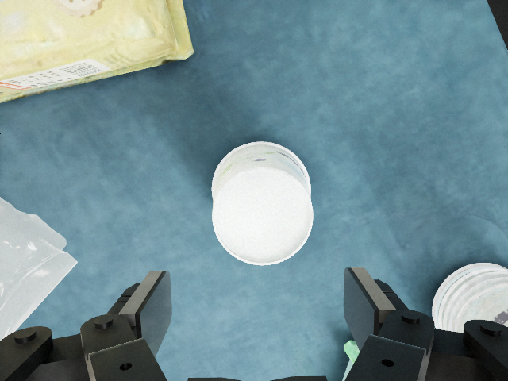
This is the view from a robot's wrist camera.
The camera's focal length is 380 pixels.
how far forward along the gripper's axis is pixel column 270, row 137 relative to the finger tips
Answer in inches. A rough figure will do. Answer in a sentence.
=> The fingertips would come level with pixel column 270, row 137 after a forward move of 5 inches.
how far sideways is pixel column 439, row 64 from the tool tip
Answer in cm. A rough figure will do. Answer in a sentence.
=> The sideways correction needed to align the end effector with pixel column 439, row 64 is 13 centimeters to the right.
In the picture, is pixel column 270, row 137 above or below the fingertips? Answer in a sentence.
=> In the picture, pixel column 270, row 137 is above the fingertips.
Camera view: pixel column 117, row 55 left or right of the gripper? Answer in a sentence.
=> Measured against the claw, pixel column 117, row 55 lies left.
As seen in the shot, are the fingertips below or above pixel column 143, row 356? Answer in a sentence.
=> The fingertips appear above pixel column 143, row 356 in the shot.
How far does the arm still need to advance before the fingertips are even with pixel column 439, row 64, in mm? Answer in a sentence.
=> The fingertips would come level with pixel column 439, row 64 after a forward move of 135 millimeters.
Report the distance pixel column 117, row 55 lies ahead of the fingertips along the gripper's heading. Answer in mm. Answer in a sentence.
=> To be level with pixel column 117, row 55, the gripper must still advance 97 millimeters.
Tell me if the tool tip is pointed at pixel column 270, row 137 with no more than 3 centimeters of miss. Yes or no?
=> no
